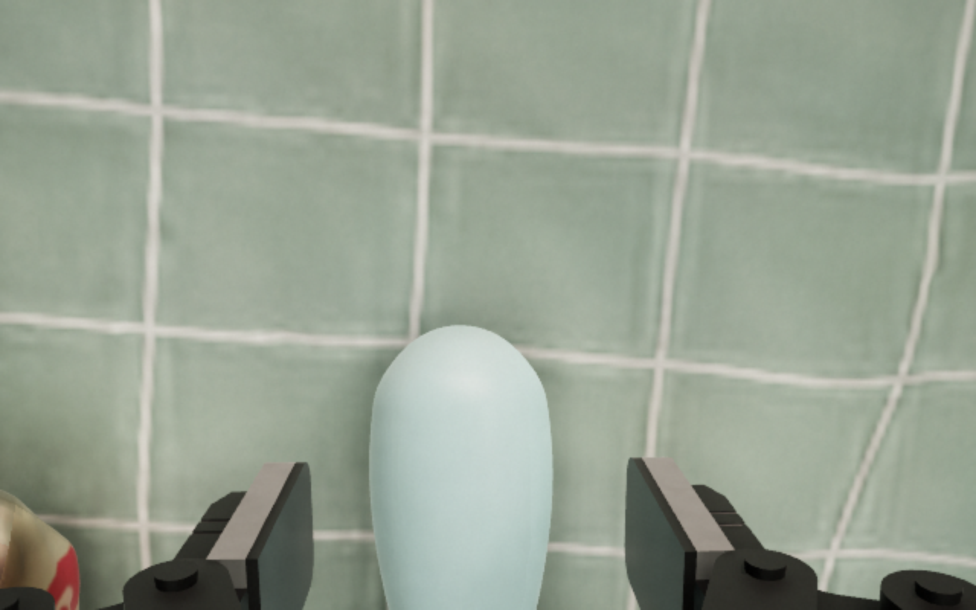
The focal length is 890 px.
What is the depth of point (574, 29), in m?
0.156
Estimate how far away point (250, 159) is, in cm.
15.9
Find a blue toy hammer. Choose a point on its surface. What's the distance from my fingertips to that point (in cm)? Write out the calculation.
Where the fingertips would meet: at (470, 520), depth: about 15.0 cm
Blue toy hammer: at (444, 526), depth: about 14.0 cm
Forward = object depth - fingertip depth = 14.0 - 15.0 = -1.0 cm
Right of the fingertips: about -0.4 cm
Down from the fingertips: about -0.1 cm
Straight-line distance = sqrt(forward^2 + right^2 + down^2) = sqrt((-1.0)^2 + (-0.4)^2 + (-0.1)^2) = 1.1 cm
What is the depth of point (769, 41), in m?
0.158
